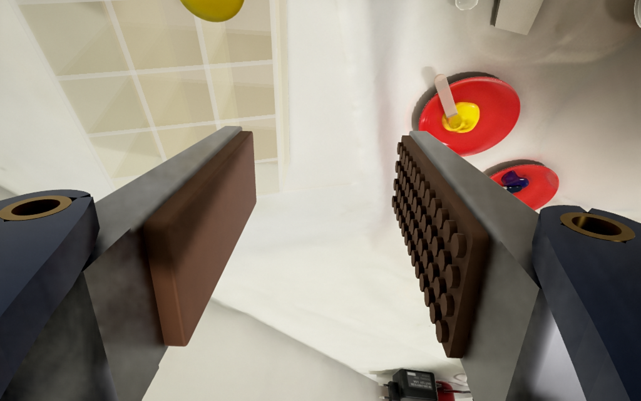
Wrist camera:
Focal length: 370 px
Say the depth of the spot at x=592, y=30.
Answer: 7.9 in.
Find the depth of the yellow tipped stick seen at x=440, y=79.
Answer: 8.5 in.
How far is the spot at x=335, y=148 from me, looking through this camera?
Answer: 9.3 in.
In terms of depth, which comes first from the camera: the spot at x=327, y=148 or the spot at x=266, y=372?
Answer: The spot at x=327, y=148.
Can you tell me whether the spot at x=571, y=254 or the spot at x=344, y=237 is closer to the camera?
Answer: The spot at x=571, y=254.
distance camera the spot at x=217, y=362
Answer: 16.8 in.
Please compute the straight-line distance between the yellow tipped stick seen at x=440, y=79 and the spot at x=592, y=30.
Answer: 3.2 in.
